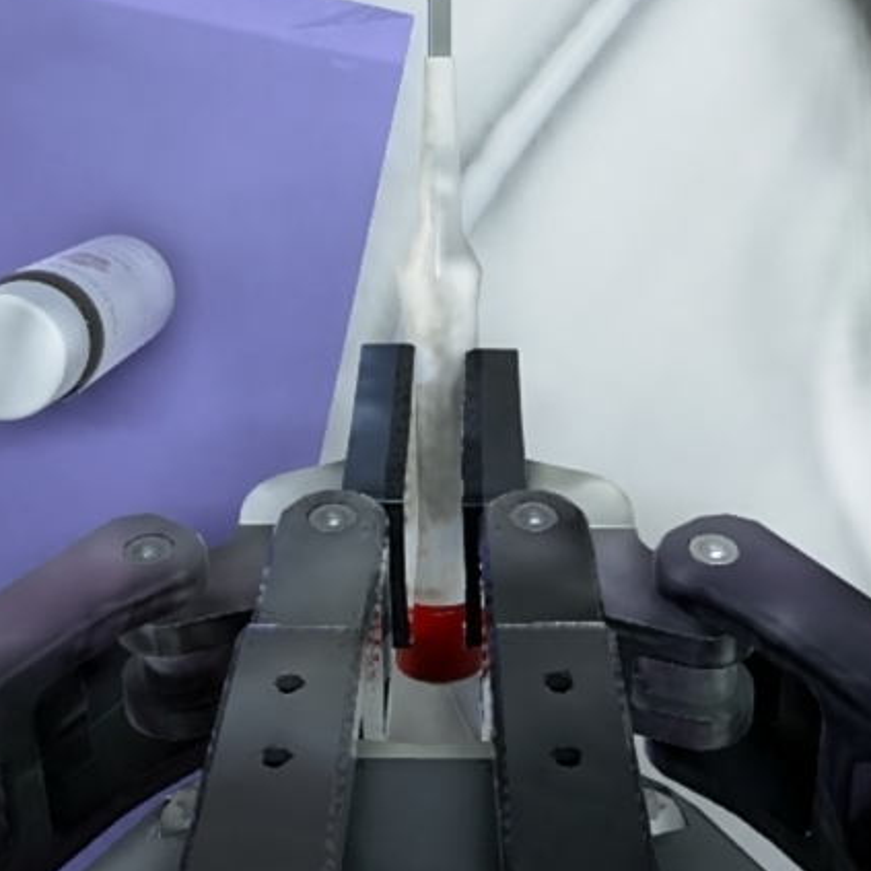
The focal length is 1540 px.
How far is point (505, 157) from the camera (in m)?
0.294
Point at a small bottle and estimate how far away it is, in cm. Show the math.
Pixel: (38, 314)
Endpoints: (31, 265), (84, 388)
Apparent size = sqrt((84 - 31)**2 + (388 - 265)**2) = 134 px
Physical size ~ 2.3 cm
Distance = focal length * physical size / apparent size = 1540 * 2.3 / 134 = 26.4 cm
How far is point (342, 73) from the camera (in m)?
0.317
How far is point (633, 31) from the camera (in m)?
0.317
